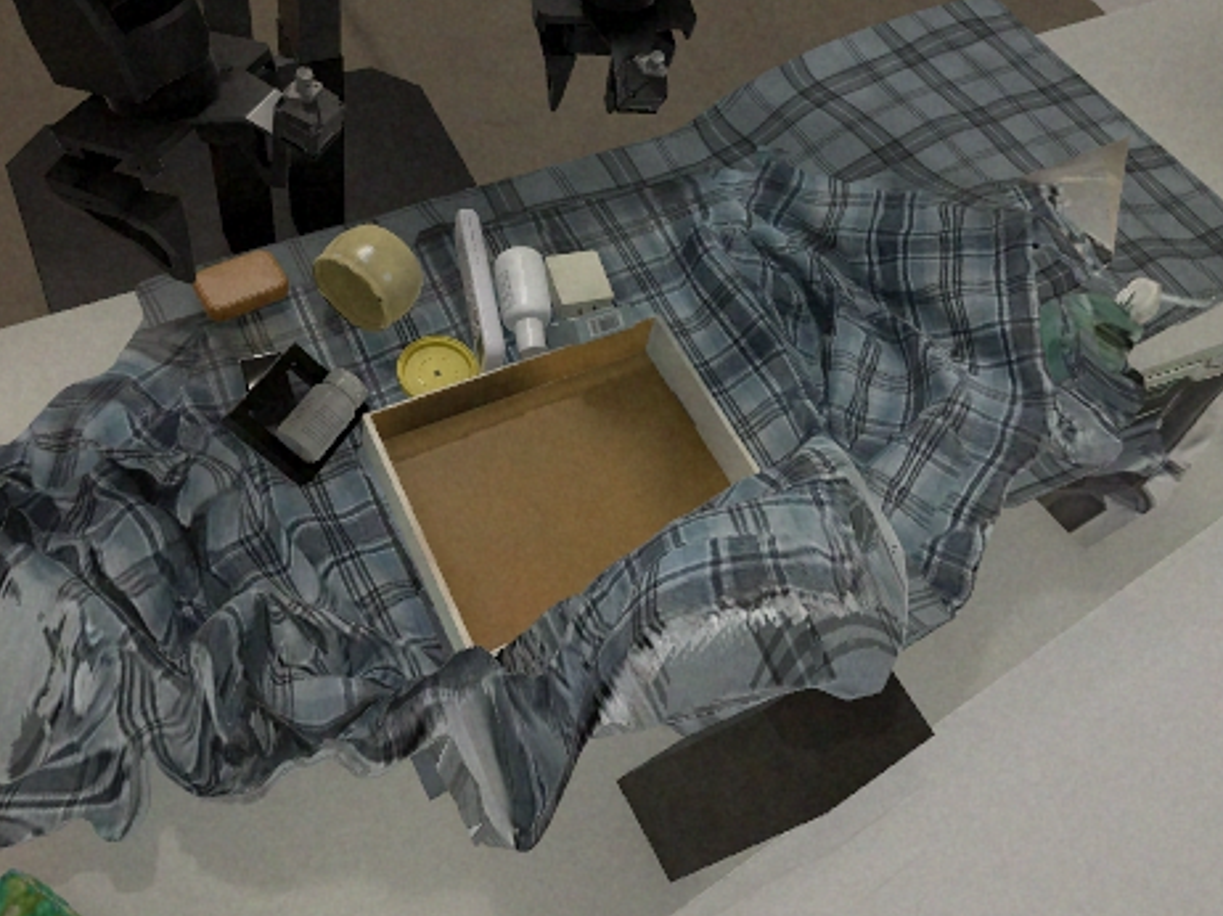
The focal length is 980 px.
Across, is the pale yellow round pot at pixel <371, 276> bigger than 16 centimeters?
Options: No | Yes
=> No
how far the long white case at pixel <488, 345> from the orange rounded block at pixel <223, 303>
Options: 46.8 centimeters | 30.2 centimeters | 19.5 centimeters
=> 19.5 centimeters
